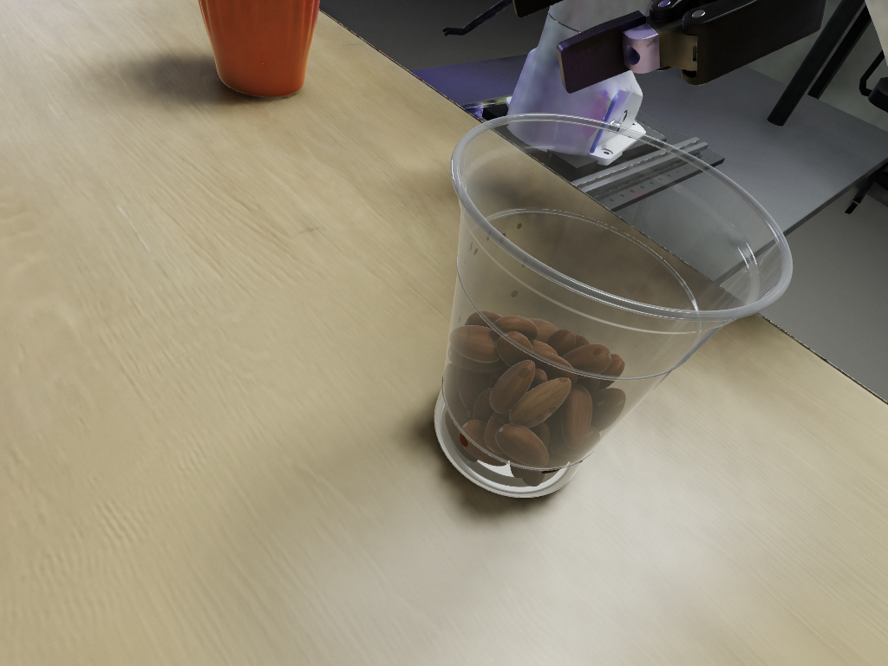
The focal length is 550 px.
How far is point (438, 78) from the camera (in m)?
0.932
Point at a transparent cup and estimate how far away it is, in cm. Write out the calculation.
Pixel: (581, 171)
Edge pixels: (444, 371), (692, 155)
Size in pixels = √((692 - 444)² + (371 - 155)²) = 329 px
Real size ≈ 11.3 cm
Depth = focal length · real size / size in pixels = 550 · 11.3 / 329 = 18.9 cm
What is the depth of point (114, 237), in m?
0.279
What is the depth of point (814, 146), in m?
1.056
